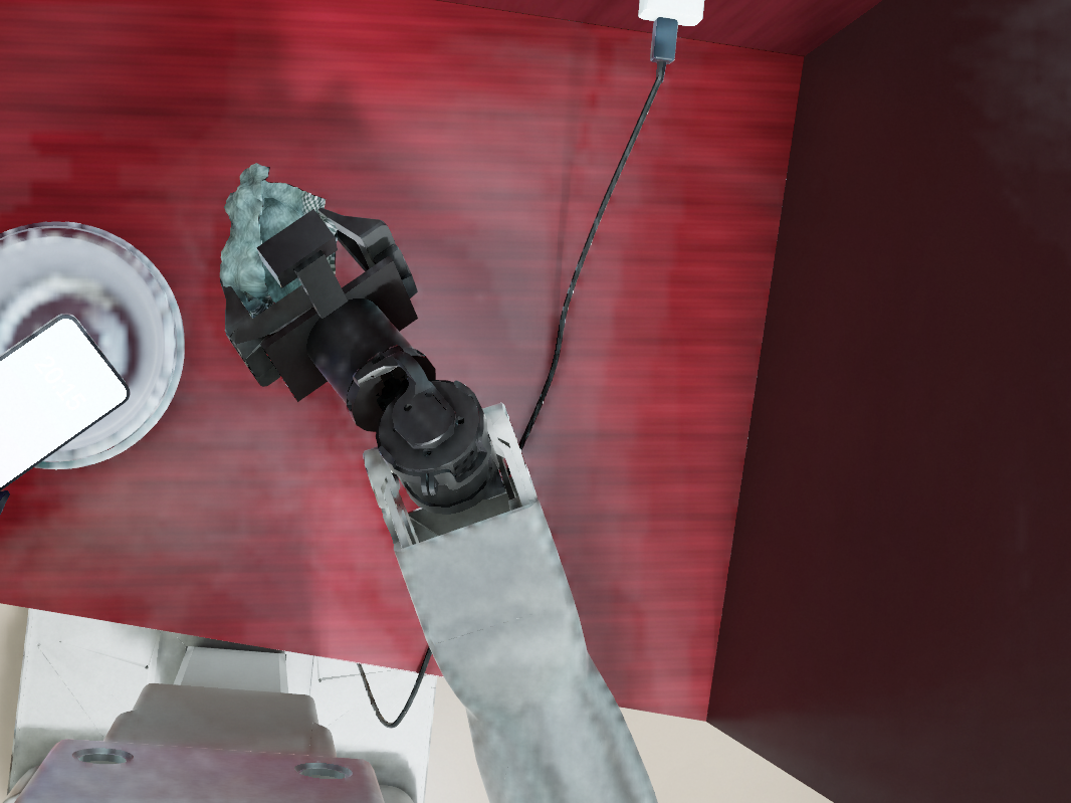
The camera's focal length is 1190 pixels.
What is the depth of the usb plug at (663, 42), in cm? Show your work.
Real span ~ 3.6 cm
Edge pixels: (661, 70), (666, 18)
Apparent span = sqrt((666 - 661)**2 + (70 - 18)**2) = 52 px
Distance = focal length * real span / apparent span = 1190 * 3.6 / 52 = 82.4 cm
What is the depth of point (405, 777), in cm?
147.0
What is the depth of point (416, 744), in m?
1.474
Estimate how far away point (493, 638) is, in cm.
71.0
